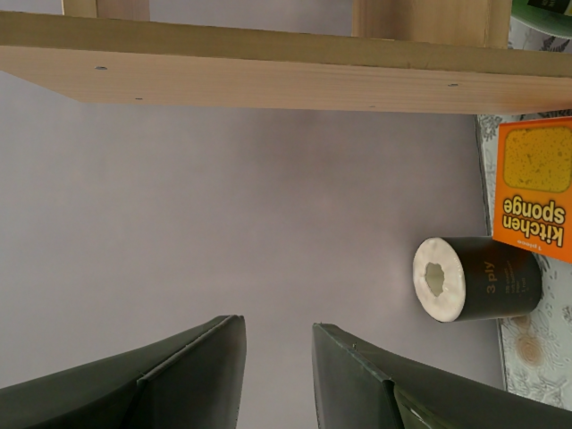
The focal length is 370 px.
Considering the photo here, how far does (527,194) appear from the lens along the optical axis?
38.4 cm

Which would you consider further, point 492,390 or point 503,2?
point 503,2

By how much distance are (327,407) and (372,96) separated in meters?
0.271

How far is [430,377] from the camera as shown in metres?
0.038

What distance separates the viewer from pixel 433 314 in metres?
0.445

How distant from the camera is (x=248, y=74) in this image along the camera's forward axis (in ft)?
0.705

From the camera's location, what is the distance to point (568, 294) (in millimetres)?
388

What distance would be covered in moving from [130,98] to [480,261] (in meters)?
0.395

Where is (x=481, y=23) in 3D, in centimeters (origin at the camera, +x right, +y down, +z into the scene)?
(11.0, -10.8, 20.6)

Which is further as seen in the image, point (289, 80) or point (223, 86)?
point (223, 86)

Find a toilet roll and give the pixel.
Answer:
(479, 294)

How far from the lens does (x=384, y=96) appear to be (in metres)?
0.301

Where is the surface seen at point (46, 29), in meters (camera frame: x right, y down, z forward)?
(-0.104, -0.080, 0.159)

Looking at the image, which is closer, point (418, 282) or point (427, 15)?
point (427, 15)

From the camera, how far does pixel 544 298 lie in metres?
0.416

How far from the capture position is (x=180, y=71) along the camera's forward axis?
0.208 m

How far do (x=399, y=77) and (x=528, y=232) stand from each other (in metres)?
0.271

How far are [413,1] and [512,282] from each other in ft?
1.029
